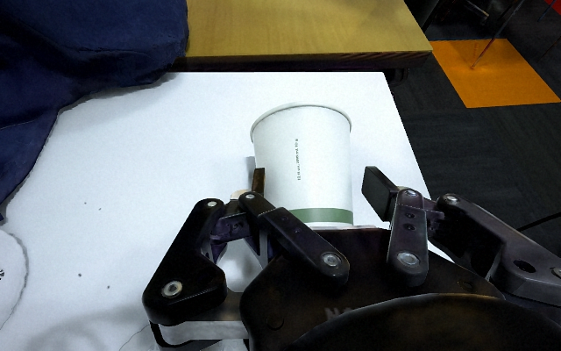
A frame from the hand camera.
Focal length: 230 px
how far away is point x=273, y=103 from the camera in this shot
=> Roughly 28.0 cm.
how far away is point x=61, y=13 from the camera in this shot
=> Roughly 19.4 cm.
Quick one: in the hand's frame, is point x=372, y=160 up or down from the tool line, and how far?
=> 1.7 cm down.
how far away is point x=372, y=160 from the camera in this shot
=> Roughly 24.9 cm.
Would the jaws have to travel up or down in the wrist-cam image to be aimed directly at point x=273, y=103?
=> Up.
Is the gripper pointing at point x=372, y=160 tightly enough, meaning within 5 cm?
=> No.
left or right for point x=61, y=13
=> Left.
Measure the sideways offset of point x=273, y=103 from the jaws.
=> 2.6 cm to the left.
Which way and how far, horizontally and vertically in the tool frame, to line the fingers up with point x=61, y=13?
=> 20.3 cm to the left, then 11.4 cm up.
